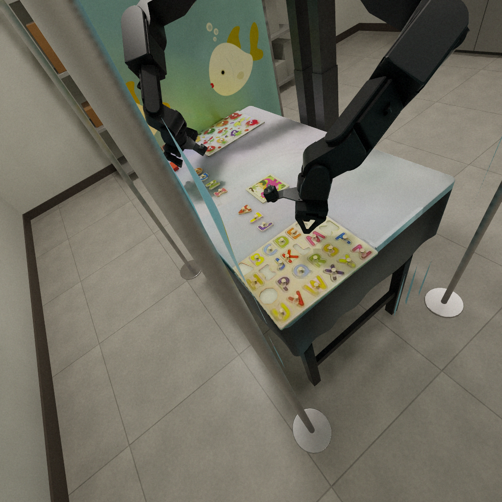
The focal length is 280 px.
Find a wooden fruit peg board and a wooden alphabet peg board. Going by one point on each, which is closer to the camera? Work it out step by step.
Wooden fruit peg board: at (216, 137), depth ≈ 121.6 cm
Wooden alphabet peg board: at (266, 291), depth ≈ 65.9 cm
Compare the depths: 65.9 < 121.6
Answer: wooden alphabet peg board
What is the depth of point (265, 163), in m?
1.001
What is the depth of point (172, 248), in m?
1.956
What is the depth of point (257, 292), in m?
0.660
